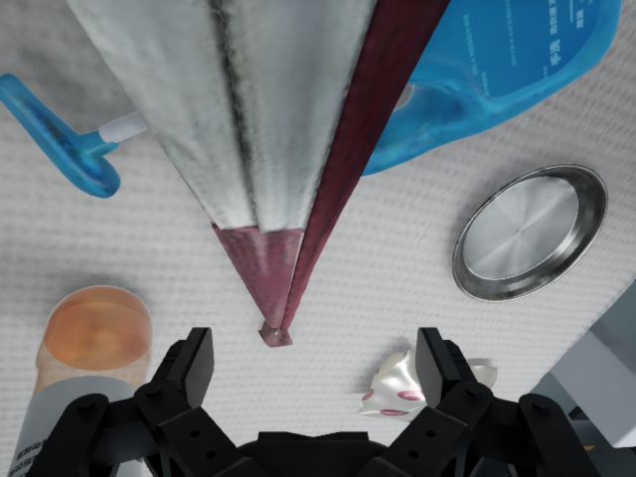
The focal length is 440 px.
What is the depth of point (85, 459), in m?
0.116
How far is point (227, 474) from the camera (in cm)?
10.1
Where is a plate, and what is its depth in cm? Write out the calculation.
Position in the image: (537, 227)
Opposite edges: (458, 287), (602, 179)
Apparent span = sqrt((602 - 458)^2 + (287 - 179)^2) = 180 px
Actual span ≈ 14.1 cm
Depth = focal length * actual span / apparent span = 440 * 14.1 / 180 = 34.5 cm
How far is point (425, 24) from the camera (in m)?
0.179
